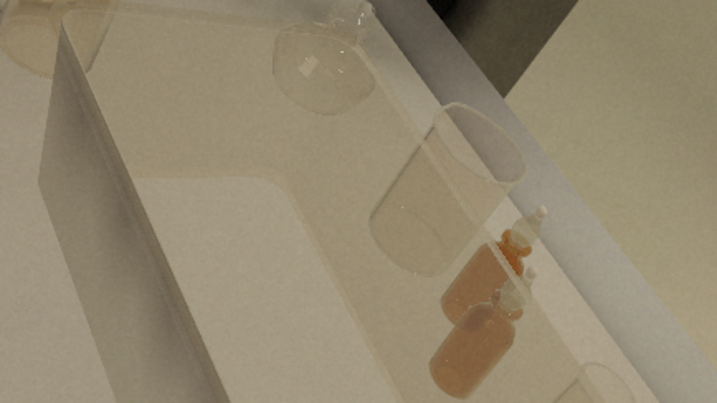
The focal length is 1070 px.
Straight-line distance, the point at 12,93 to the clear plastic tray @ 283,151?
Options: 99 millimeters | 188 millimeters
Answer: 188 millimeters
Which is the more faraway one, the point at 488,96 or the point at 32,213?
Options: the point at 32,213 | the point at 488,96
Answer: the point at 488,96
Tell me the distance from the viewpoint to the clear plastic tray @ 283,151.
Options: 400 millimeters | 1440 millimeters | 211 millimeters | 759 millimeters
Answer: 759 millimeters
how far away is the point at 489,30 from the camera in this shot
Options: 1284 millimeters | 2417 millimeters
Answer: 1284 millimeters
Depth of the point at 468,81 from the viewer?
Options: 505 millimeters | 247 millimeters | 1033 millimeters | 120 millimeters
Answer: 1033 millimeters
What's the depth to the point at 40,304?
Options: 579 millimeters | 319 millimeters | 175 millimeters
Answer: 579 millimeters
